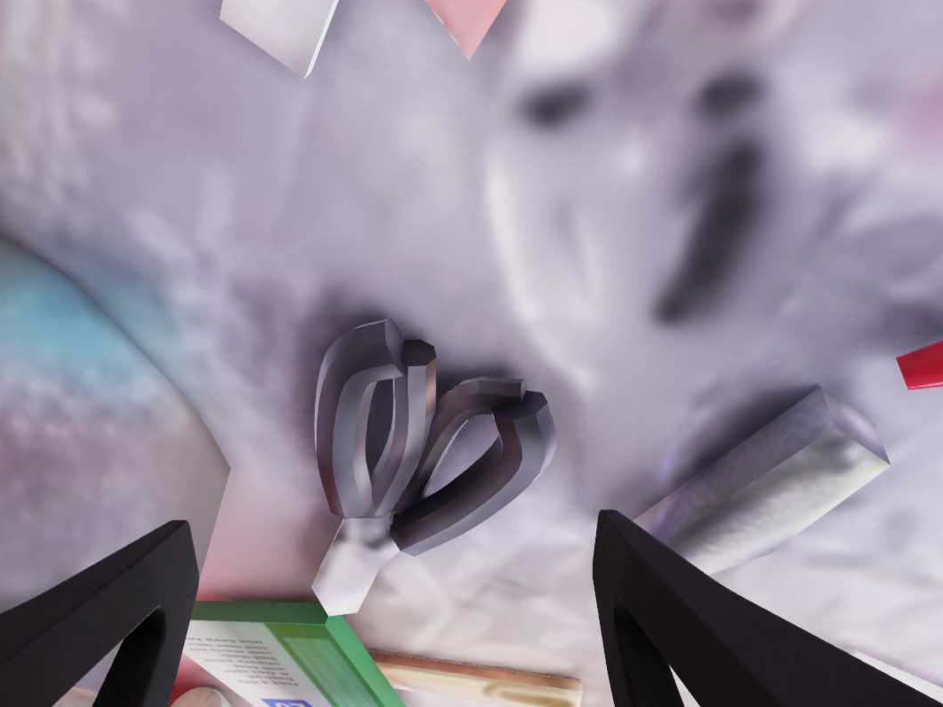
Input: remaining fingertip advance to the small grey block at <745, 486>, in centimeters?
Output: 3.5 cm.
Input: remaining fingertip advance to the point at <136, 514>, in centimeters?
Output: 3.8 cm.
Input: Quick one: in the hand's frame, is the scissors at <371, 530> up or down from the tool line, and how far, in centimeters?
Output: 4.9 cm down.
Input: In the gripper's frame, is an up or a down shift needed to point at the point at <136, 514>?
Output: Down.
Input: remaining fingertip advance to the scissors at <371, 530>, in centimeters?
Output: 6.3 cm.
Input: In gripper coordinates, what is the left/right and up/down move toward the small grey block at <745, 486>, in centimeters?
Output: 7.8 cm right / 1.3 cm down.
